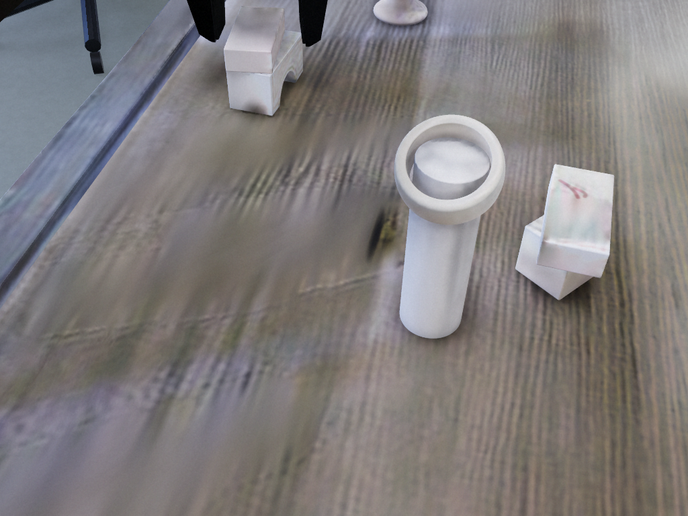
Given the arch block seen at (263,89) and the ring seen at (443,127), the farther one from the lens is the arch block.
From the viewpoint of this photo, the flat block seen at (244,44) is 44.5 cm away.
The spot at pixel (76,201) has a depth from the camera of 41.0 cm.
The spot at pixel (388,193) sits 41.6 cm from the camera.
